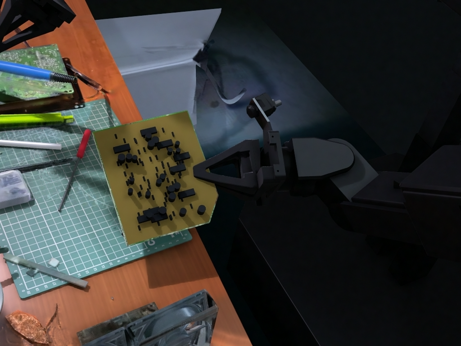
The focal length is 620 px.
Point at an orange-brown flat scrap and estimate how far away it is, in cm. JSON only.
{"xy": [20, 318], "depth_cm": 67.4}
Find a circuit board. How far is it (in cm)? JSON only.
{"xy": [143, 202], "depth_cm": 73.9}
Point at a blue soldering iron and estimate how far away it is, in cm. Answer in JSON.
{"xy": [45, 74], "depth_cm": 84.5}
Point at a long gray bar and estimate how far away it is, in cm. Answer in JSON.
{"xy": [80, 283], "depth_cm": 71.4}
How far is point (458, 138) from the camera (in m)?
1.256
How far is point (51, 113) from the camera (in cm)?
88.8
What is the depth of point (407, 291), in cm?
141.6
